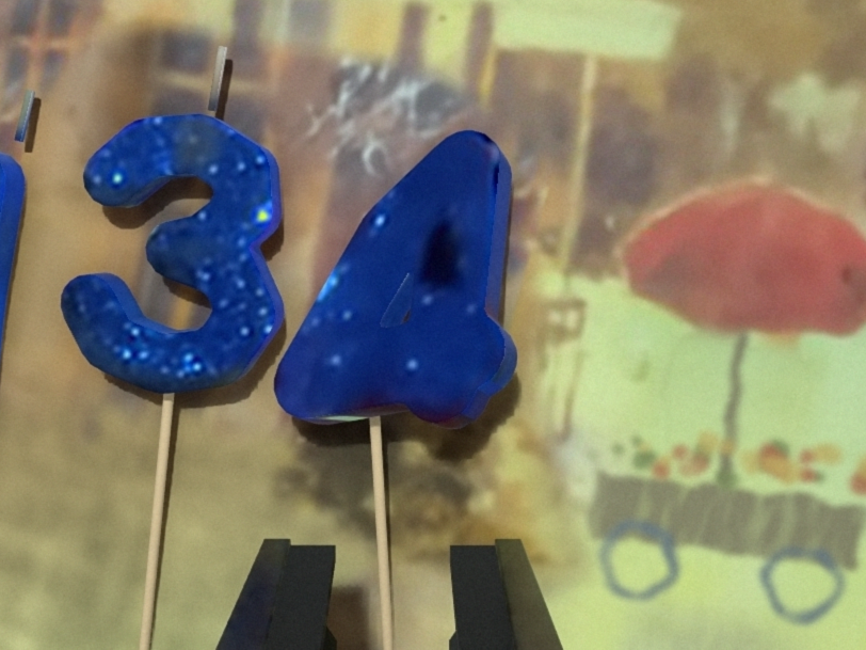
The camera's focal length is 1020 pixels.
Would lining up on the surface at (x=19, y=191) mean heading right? No.
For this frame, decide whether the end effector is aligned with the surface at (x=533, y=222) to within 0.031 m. No.
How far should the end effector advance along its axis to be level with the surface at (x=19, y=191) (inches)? 1.8 in.
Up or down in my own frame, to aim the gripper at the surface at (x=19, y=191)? Up.
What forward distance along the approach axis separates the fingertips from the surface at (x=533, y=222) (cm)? 3.9 cm.
